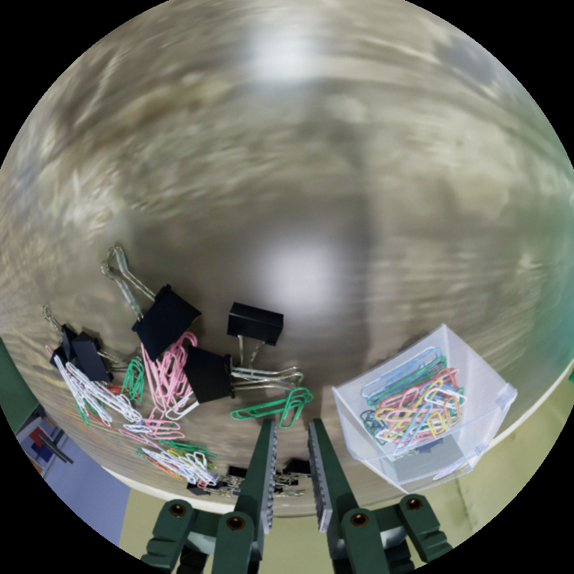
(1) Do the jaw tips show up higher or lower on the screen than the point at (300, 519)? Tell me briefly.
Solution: In the photo, the jaw tips appear higher than the point at (300, 519).
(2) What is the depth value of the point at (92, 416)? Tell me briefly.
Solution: Maybe 12.8 centimeters.
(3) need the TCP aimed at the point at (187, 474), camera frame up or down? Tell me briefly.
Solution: Looks like down.
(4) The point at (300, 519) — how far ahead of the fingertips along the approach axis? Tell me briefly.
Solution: Around 16.0 centimeters to go.
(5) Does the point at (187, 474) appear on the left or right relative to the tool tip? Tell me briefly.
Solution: Left, as far as I can tell.
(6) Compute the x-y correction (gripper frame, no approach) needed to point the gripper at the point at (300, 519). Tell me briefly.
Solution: Go 2.6 centimeters right and 39.7 centimeters down.
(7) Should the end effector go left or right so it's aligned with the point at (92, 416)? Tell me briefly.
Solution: Left, I think.
